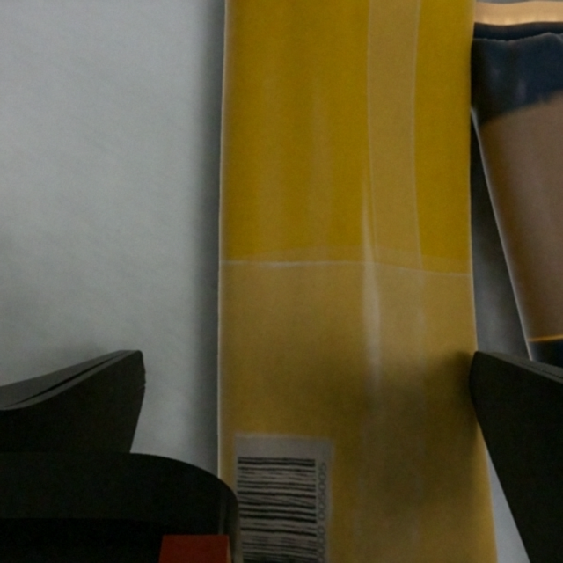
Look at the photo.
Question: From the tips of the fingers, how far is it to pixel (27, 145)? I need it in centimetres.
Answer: 11.6 centimetres

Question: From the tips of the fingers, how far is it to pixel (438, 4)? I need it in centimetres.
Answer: 9.8 centimetres

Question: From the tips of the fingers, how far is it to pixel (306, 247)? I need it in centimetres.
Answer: 2.5 centimetres

